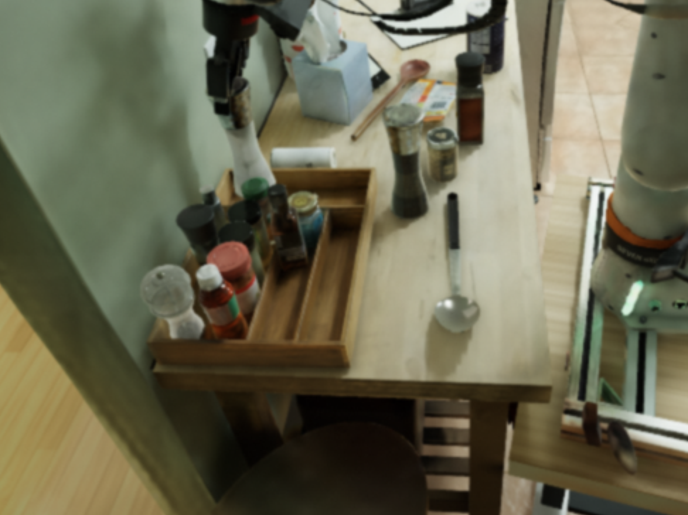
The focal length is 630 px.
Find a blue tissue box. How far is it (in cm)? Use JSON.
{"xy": [320, 85], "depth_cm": 122.3}
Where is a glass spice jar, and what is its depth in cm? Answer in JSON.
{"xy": [473, 78], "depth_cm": 110.0}
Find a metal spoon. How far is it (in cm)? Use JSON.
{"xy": [457, 307], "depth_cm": 89.5}
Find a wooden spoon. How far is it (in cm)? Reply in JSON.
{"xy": [411, 67], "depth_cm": 141.2}
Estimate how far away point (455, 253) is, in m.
0.968
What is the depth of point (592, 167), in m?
2.551
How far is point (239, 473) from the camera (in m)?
1.184
